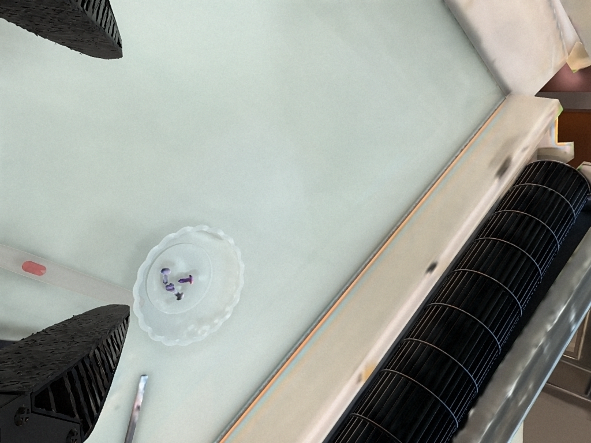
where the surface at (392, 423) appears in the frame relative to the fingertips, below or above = below
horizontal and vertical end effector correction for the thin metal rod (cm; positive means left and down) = 6, 17
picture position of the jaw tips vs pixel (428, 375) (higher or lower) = higher
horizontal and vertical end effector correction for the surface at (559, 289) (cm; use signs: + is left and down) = -29, 10
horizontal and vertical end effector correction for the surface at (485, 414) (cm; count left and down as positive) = -20, 20
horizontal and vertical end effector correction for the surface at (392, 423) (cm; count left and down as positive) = -13, 21
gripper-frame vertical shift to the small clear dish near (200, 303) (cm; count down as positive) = 9
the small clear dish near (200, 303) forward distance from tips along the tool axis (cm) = 14
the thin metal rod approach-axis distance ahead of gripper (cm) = 11
